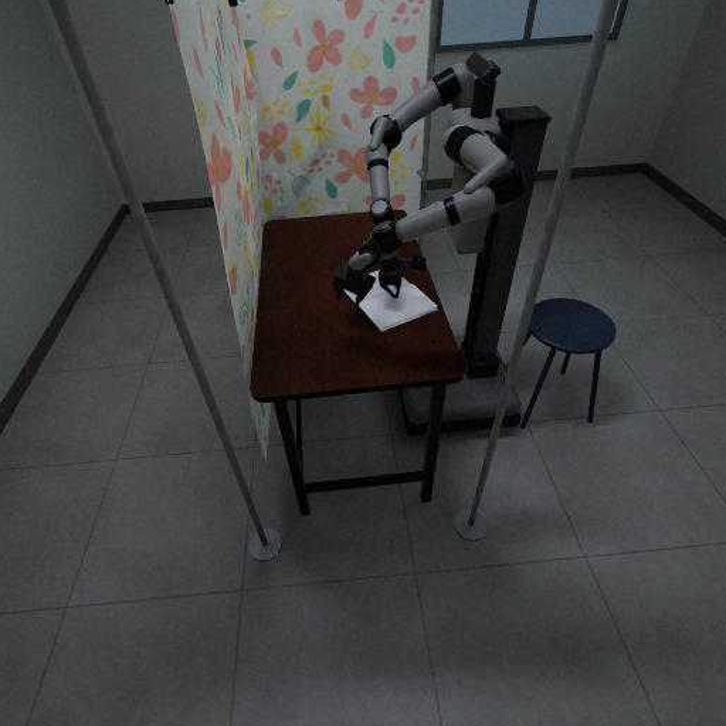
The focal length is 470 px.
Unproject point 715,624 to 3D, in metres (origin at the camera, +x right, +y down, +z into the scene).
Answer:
(1.103, 0.820, 1.518)

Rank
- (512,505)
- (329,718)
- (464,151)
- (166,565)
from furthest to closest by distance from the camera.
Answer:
(512,505), (166,565), (329,718), (464,151)

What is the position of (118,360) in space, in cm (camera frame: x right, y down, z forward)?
(-130.1, -1.1, 247.1)

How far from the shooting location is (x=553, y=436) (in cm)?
205.0

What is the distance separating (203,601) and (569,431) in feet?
5.223

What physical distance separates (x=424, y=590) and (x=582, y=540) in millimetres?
602

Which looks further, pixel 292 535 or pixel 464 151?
pixel 292 535

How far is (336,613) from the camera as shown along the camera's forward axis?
1562 mm

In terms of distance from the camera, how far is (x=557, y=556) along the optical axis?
1.681 metres

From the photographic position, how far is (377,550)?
1.709 metres

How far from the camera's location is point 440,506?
182.6 cm

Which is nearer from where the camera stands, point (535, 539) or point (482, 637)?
point (482, 637)

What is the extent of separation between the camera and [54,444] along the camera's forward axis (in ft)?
6.847

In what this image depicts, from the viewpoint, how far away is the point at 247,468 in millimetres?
1971

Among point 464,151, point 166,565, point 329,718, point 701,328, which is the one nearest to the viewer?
point 464,151

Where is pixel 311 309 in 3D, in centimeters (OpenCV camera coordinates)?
(-17.0, -17.3, 153.0)

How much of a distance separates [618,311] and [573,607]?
1691mm

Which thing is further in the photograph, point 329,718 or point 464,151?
point 329,718

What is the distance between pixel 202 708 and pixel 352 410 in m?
1.204

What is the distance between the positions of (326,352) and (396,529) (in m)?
0.790

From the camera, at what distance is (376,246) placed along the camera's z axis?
114.6 cm

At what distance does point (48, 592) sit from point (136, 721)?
56.8cm

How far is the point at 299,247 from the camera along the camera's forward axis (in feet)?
5.949
